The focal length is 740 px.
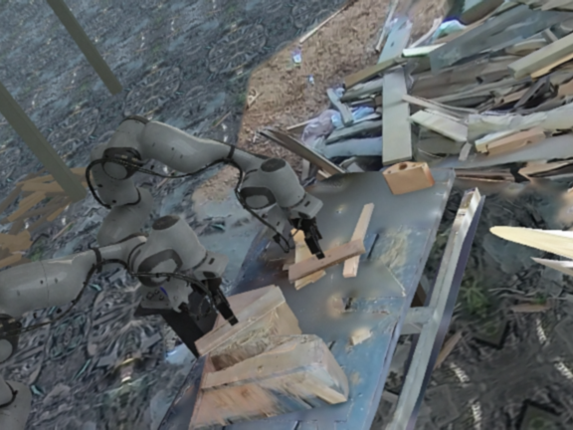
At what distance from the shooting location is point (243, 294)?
6.961 feet

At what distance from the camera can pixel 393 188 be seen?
2.406 metres

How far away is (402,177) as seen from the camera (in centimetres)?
236.4

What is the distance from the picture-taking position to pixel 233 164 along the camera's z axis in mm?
2215

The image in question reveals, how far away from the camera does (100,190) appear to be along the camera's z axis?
224.5cm

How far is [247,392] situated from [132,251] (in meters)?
0.460

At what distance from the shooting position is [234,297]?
2.130 meters

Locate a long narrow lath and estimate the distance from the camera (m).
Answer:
(362, 222), 2.370 m

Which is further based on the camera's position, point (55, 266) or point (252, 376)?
point (252, 376)

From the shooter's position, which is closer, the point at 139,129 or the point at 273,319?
the point at 273,319

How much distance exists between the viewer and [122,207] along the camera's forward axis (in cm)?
236.1

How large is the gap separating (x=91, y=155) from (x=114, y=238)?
0.273 metres

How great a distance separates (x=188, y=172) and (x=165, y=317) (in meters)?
0.706

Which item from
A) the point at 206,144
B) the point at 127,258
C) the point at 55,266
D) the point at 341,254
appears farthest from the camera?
the point at 341,254

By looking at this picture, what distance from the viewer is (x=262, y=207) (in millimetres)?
2135

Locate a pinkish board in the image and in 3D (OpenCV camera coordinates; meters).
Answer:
[337, 253], at (0.158, 0.118, 2.290)

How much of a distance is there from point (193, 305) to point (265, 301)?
0.649 m

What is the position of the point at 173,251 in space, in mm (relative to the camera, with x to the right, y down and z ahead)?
(-274, 88, 1807)

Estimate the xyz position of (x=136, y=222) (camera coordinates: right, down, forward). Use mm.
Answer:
(-475, 24, 2364)
